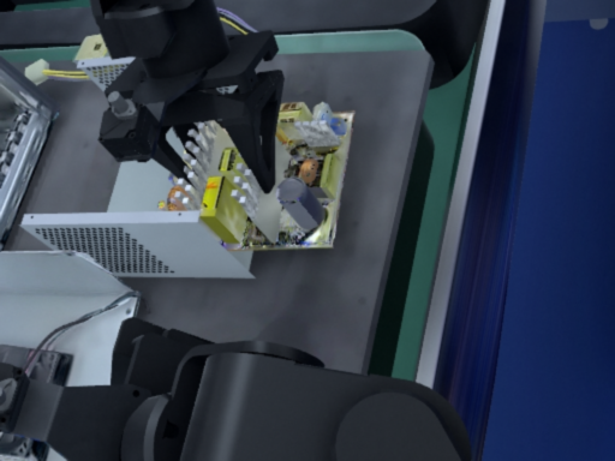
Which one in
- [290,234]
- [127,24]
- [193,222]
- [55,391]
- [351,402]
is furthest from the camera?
[290,234]

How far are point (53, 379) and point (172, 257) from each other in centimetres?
12.6

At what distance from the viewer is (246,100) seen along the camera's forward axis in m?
0.612

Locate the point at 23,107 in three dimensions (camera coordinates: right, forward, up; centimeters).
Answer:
(-25.0, 87.3, 10.8)

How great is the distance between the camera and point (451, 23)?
80.7cm

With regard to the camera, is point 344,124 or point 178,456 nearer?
point 178,456

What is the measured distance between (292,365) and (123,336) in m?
0.144

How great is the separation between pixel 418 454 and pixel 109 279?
0.412 metres

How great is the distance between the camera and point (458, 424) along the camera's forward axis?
0.361m

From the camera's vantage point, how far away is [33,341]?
0.755 meters

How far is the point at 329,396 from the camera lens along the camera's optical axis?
37.2cm

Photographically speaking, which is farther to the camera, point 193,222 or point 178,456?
point 193,222

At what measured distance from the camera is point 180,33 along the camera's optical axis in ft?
1.982

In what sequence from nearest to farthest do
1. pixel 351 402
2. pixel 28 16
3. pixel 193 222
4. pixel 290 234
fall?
pixel 351 402, pixel 193 222, pixel 290 234, pixel 28 16

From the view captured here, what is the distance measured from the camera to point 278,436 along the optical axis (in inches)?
14.53

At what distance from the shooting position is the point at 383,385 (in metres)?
0.371

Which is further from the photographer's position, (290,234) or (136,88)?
(290,234)

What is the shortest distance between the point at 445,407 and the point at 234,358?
0.083 metres

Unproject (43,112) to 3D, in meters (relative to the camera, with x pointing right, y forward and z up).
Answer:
(-0.224, 0.843, 0.101)

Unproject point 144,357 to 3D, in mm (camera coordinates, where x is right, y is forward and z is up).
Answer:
(-77, 467, -60)

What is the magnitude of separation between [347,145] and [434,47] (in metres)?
0.157

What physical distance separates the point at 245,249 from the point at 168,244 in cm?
5.4

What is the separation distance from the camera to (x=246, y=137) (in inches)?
24.72
